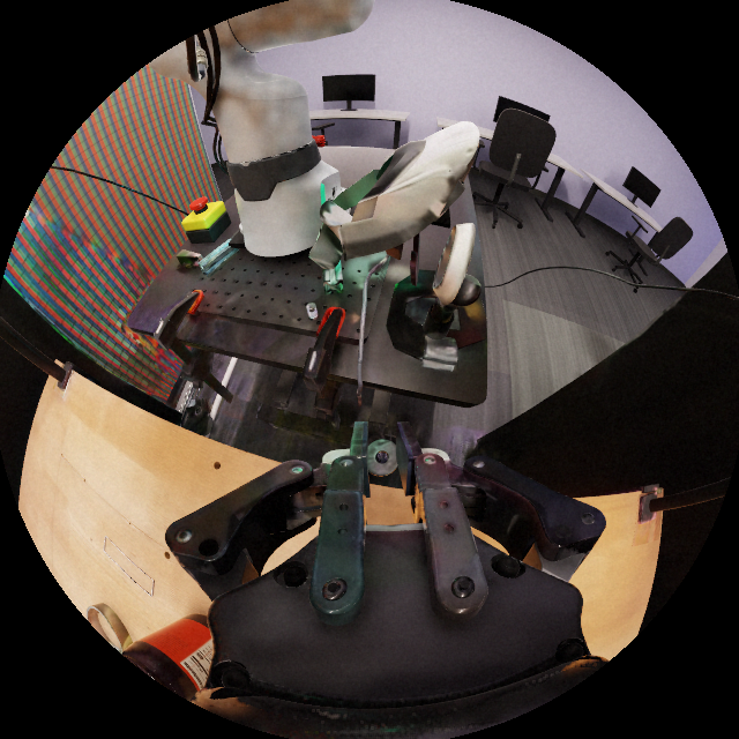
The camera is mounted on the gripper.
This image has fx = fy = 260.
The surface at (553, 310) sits one hundred forty-nine centimetres from the camera.
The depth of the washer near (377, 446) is fourteen centimetres.
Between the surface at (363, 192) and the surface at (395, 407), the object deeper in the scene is the surface at (395, 407).
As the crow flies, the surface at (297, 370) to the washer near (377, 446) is nineteen centimetres.
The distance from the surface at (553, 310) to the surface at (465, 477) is one hundred ninety-four centimetres.
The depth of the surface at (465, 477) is nine centimetres.
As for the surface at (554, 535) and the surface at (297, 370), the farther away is the surface at (297, 370).
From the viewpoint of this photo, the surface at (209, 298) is thirty-three centimetres away.
